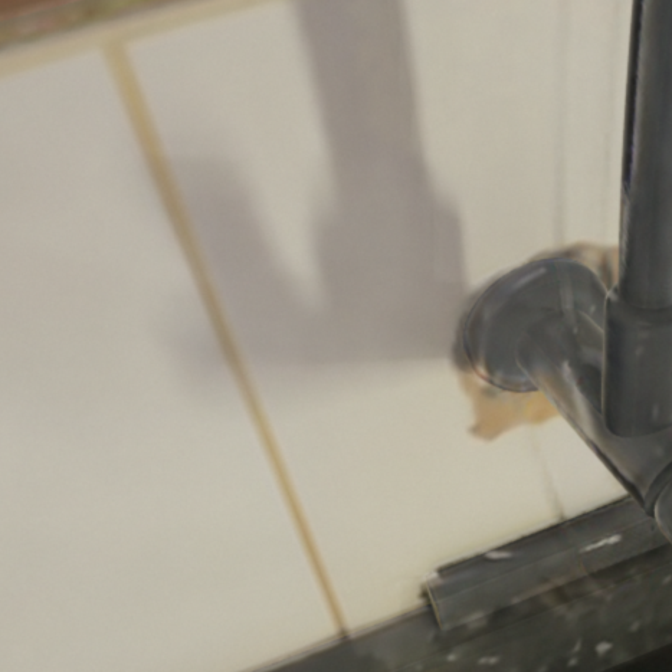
Question: What depth does the camera see point [596, 294] at?
Answer: 27.9 centimetres

Question: What depth does the camera see point [629, 428] at?
Answer: 23.6 centimetres

Question: What depth does the camera see point [645, 255] at?
Answer: 20.3 centimetres

